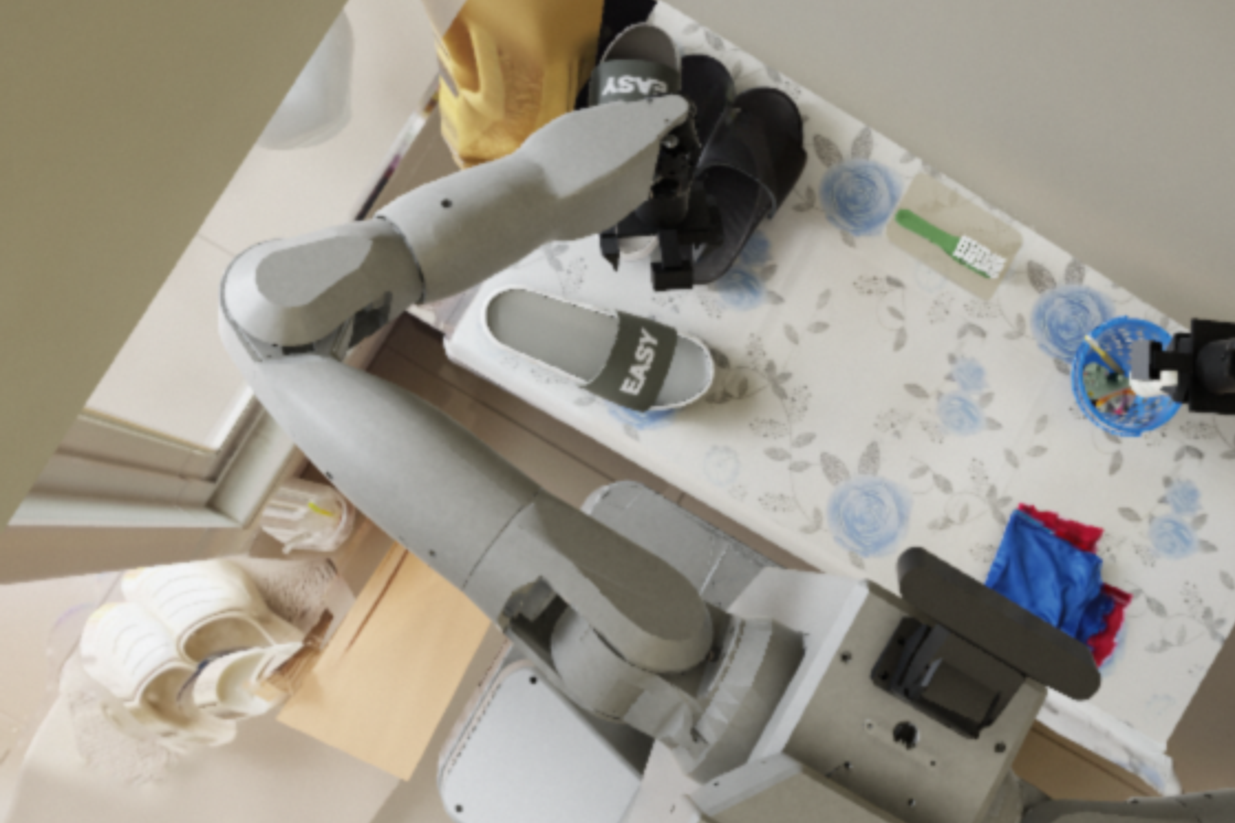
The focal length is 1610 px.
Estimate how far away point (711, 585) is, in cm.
219.9
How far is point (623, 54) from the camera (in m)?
1.962
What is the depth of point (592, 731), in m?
1.979
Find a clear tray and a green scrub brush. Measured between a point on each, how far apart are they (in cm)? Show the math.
Clear tray: at (971, 212), depth ≈ 205.4 cm
Green scrub brush: at (958, 252), depth ≈ 202.1 cm
Difference across the image ≈ 5.8 cm
Depth difference = 205.4 - 202.1 = 3.3 cm
Distance = √(difference across the image² + depth difference²) = √(5.8² + 3.3²) = 6.7 cm
